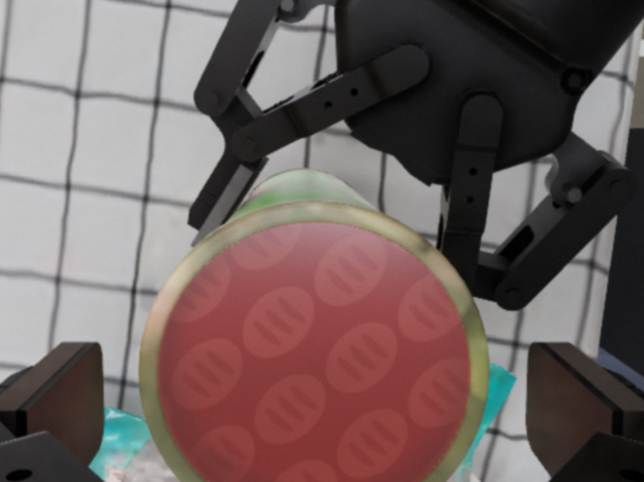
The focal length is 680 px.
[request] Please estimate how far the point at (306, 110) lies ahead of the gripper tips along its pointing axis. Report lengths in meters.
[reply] Approximately 0.074 m
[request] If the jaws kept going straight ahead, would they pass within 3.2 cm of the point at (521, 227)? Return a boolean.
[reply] False
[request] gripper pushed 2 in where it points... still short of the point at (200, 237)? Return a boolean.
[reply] True
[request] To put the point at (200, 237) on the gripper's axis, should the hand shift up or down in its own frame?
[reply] Up
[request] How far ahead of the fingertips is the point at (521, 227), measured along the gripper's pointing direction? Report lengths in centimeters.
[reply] Approximately 9.9 cm
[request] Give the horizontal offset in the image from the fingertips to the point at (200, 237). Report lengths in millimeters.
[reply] Left: 38 mm
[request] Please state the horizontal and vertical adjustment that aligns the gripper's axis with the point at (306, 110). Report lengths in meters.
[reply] Left: 0.001 m and up: 0.059 m
